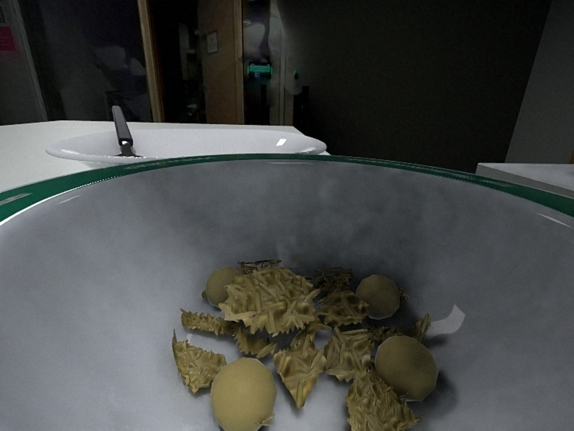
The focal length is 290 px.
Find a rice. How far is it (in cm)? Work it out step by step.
Position in the image: (323, 284)
Endpoints: (315, 284), (353, 274)
Apparent size = sqrt((353 - 315)^2 + (284 - 274)^2) = 39 px
Physical size: about 1.5 cm
Depth = focal length * physical size / apparent size = 290 * 1.5 / 39 = 11.2 cm
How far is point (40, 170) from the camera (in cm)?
30.2
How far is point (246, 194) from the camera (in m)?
0.13
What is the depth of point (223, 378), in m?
0.06
